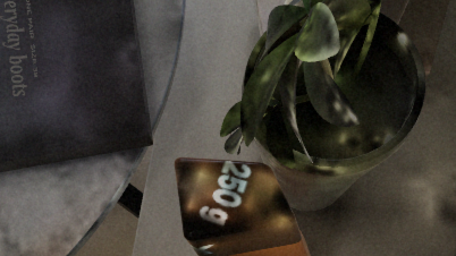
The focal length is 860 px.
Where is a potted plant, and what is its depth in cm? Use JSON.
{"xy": [331, 53], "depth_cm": 62.2}
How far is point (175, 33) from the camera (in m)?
1.060
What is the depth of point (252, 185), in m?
0.847
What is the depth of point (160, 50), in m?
1.057
